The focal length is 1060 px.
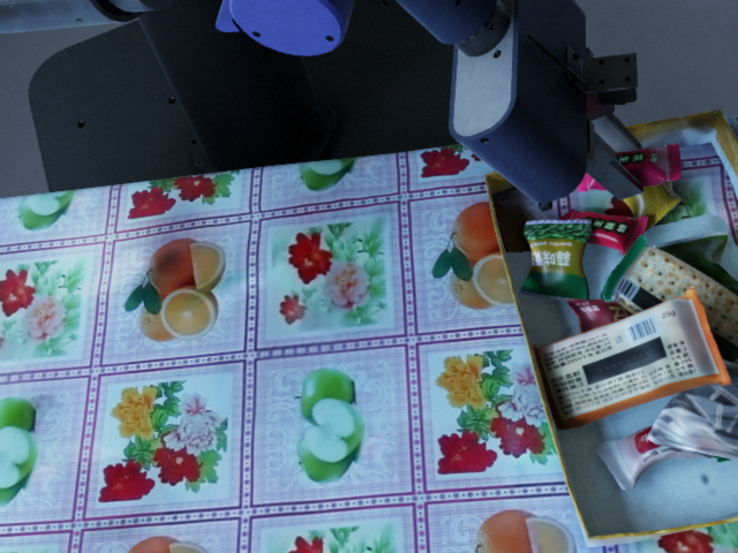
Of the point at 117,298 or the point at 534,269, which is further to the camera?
the point at 117,298

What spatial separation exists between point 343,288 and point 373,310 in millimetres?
32

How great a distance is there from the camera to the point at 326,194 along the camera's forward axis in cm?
87.6

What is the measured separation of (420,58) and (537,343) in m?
0.708

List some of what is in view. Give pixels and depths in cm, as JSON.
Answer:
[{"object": "red white small pack", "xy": [623, 460], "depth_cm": 71.4}, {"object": "green pea snack pouch", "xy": [550, 266], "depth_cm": 79.1}, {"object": "pink-red candy pack", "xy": [662, 168], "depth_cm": 74.7}, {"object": "orange white snack pack", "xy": [608, 372], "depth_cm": 72.0}]

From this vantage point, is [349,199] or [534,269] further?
[349,199]

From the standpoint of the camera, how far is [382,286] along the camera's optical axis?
0.831m

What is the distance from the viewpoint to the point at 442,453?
2.474 ft

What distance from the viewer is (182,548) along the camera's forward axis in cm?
75.1

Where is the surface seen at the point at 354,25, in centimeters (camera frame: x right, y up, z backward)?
(-2.0, 34.3, -144.9)

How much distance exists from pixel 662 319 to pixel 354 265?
0.821 feet

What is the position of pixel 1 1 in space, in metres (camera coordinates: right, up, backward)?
(-0.212, 0.159, -0.612)

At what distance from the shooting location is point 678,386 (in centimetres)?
69.5

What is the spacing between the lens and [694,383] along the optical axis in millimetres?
691

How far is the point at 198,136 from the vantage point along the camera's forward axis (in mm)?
1306

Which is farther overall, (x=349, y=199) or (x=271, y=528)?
(x=349, y=199)

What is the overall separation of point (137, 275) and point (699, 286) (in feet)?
1.450

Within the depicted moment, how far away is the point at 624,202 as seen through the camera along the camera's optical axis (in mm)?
824
